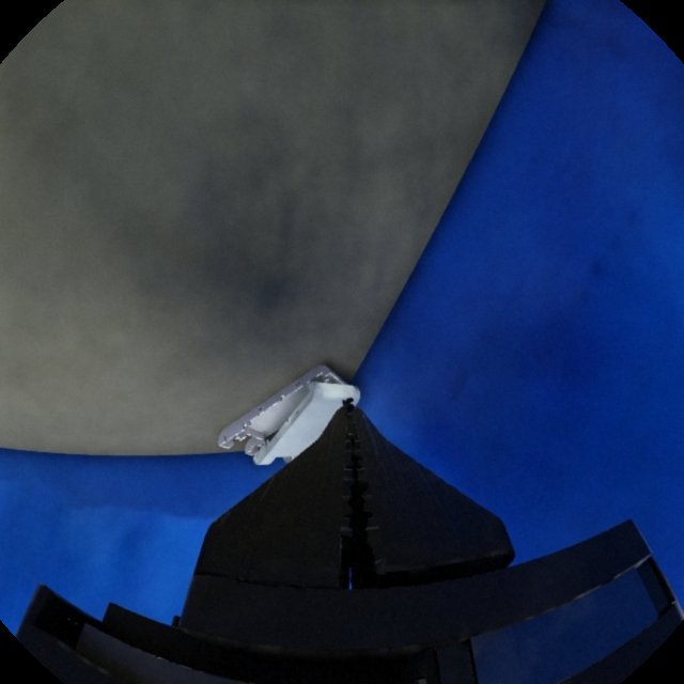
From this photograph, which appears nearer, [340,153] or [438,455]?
[340,153]

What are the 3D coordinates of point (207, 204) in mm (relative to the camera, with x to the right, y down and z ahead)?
(-52, -53, 102)

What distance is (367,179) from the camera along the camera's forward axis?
0.394 ft

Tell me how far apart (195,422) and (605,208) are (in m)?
0.260

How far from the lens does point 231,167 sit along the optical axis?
3.75 inches

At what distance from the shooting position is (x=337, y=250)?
142 mm

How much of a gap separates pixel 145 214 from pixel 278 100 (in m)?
0.065

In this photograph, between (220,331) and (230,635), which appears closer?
(230,635)

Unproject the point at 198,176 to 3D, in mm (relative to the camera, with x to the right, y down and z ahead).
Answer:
(-53, -61, 92)

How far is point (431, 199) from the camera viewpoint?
0.139 m

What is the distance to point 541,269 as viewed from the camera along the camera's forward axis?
0.350ft

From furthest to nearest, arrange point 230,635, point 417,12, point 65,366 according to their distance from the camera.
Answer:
point 65,366 > point 417,12 > point 230,635

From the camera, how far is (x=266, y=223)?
0.118m

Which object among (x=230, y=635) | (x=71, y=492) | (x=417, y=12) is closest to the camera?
(x=230, y=635)

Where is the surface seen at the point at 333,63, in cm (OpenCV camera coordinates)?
(-0.3, -10.2, 7.8)

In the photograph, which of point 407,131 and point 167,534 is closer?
point 407,131

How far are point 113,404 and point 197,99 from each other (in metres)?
0.172

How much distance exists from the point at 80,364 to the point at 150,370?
4.2cm

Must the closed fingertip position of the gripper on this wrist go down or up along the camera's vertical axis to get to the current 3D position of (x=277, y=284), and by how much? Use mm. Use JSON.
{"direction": "up", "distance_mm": 56}

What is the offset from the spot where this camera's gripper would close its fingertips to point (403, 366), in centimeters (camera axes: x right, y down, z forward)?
(3.5, -1.3, 7.3)

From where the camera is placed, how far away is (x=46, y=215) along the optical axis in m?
0.070

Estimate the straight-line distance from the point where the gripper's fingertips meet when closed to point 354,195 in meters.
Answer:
0.094

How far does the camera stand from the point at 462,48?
81 mm

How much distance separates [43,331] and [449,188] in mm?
220

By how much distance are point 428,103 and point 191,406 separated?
215mm

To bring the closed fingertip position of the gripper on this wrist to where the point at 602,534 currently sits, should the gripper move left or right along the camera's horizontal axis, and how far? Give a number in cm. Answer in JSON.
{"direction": "right", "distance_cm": 3.7}

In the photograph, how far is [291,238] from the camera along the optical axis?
0.128 meters
